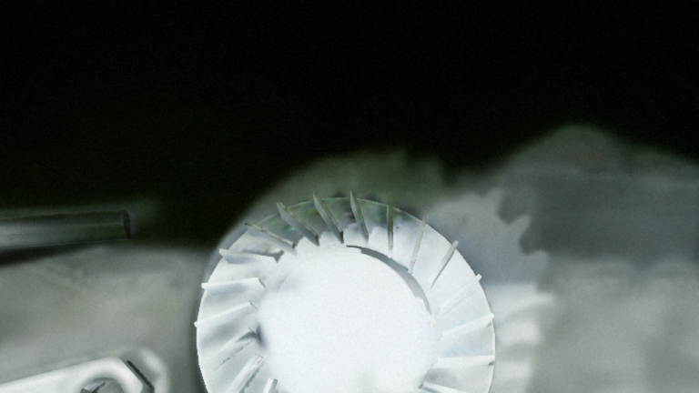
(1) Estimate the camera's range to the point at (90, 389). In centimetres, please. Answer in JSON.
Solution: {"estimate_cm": 26.4}
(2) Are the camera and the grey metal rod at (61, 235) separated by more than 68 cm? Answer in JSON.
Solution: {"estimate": false}
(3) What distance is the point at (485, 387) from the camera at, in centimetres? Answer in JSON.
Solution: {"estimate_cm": 25.8}
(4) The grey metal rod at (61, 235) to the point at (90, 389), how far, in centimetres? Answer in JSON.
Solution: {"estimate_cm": 6.3}
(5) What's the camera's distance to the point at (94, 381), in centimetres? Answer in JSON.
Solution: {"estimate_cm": 26.1}
